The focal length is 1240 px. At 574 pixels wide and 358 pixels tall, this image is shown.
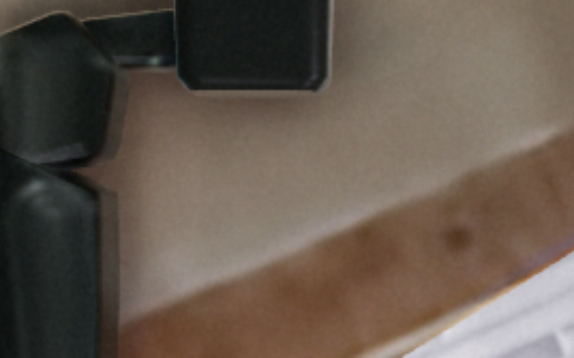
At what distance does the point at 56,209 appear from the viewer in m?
0.175

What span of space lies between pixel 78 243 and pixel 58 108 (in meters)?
0.019

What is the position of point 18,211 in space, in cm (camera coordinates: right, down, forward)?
(-3.7, 0.5, 17.5)

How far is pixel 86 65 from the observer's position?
0.577ft

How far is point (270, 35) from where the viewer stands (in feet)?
0.571

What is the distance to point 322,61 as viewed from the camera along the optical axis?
6.90 inches

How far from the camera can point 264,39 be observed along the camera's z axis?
0.174 m

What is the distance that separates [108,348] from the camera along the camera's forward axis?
18.0 centimetres

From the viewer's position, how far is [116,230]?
0.607ft

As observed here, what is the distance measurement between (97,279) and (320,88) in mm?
42

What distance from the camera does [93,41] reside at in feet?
0.582

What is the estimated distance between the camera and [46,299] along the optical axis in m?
0.174

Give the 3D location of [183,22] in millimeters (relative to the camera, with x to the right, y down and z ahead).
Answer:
(-14, -22, 175)

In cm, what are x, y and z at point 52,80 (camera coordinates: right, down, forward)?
(-3.2, -1.4, 17.6)
